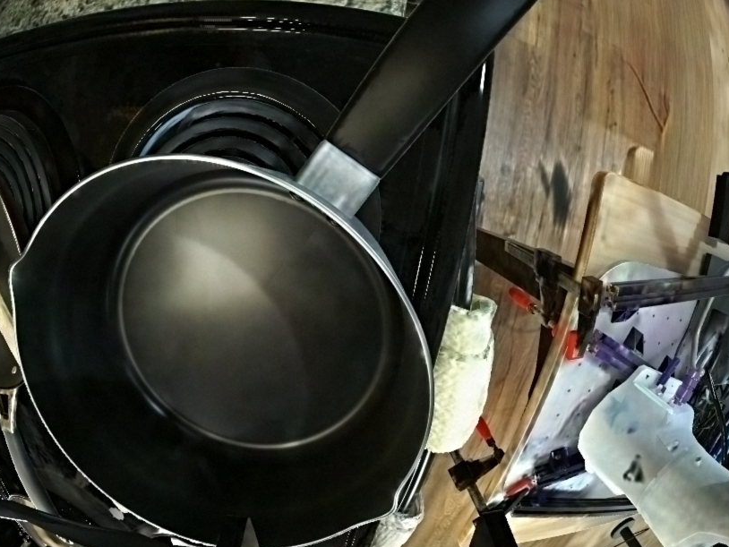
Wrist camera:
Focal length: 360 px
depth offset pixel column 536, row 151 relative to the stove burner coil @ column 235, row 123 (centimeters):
90.9
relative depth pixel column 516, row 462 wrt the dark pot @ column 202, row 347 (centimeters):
22.8
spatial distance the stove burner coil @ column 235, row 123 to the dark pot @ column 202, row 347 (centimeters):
14.3
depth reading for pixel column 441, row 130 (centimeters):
20.7
